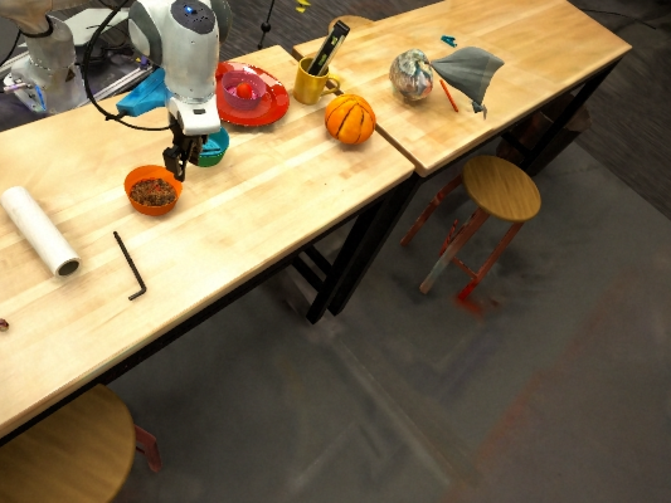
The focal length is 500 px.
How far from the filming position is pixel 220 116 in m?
1.277

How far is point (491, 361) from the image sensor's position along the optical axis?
229.3 cm

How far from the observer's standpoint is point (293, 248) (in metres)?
1.163

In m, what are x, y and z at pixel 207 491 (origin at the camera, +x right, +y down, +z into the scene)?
(-0.434, 0.809, 1.677)

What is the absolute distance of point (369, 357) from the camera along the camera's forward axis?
83.73 inches

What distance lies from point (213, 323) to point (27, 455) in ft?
3.291

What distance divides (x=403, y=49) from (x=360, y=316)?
110.5 cm

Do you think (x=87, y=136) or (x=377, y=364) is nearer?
(x=87, y=136)

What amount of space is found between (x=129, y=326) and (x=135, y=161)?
0.419 m

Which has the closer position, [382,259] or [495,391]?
[495,391]

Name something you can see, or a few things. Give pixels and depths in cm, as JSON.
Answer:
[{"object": "stool", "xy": [516, 190], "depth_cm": 200.1}, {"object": "pink bowl", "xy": [254, 82], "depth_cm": 137.5}, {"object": "orange bowl", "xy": [151, 210], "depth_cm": 104.6}, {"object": "yellow cup", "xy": [312, 84], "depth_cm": 137.4}, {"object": "thick white roll", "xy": [29, 220], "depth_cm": 92.9}]

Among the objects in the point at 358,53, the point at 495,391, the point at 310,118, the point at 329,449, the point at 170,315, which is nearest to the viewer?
the point at 170,315

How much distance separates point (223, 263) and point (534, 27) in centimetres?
180.0

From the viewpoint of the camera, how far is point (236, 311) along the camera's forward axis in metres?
2.067

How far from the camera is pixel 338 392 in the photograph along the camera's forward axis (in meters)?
2.001

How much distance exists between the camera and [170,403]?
70.72 inches

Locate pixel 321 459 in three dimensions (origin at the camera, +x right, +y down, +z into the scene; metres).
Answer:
(-0.052, 0.766, 1.842)

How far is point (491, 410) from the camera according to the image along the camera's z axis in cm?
215.6
